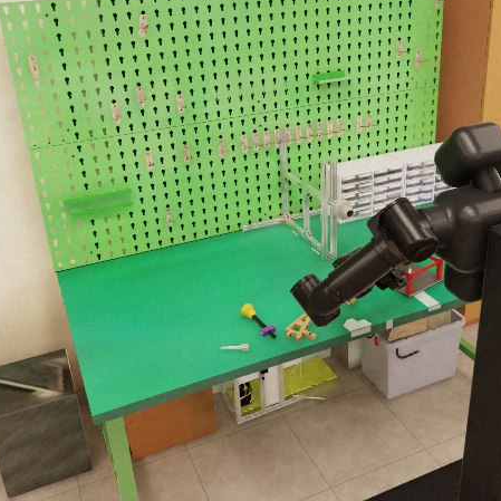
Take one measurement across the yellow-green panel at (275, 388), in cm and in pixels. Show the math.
Physical size ≈ 54.2 cm
Edges: (226, 403), (333, 372)
Size in pixels = sqrt((333 - 226)^2 + (403 - 372)^2) = 111 px
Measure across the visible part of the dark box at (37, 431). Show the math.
Physical size ≈ 51.5 cm
Edges: (18, 360), (52, 484)
Size in pixels = sqrt((52 - 18)^2 + (484 - 360)^2) = 129 px
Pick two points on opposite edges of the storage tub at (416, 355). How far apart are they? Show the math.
Physical size ≈ 47.8 cm
Edges: (363, 372), (459, 340)
Size in pixels = sqrt((459 - 363)^2 + (372 - 340)^2) = 101 px
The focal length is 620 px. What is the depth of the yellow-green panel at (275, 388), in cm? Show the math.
Distance from the camera = focal length * physical size / size in pixels = 620 * 54.2 / 111 = 302.7 cm
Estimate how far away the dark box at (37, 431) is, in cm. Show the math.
Distance from the camera = focal length * physical size / size in pixels = 620 * 51.5 / 129 = 247.5 cm
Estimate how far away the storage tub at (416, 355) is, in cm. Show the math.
Distance from the camera = focal length * physical size / size in pixels = 620 * 47.8 / 101 = 293.4 cm
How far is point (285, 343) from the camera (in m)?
1.914
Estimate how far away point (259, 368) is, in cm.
184.7
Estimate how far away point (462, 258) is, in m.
1.435
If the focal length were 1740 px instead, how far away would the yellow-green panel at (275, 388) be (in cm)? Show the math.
Distance from the camera = focal length * physical size / size in pixels = 1740 * 54.2 / 111 = 849.6 cm
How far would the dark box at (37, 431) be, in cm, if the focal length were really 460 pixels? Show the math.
Distance from the camera = focal length * physical size / size in pixels = 460 * 51.5 / 129 = 183.6 cm
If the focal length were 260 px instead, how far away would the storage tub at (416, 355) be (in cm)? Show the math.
Distance from the camera = focal length * physical size / size in pixels = 260 * 47.8 / 101 = 123.0 cm
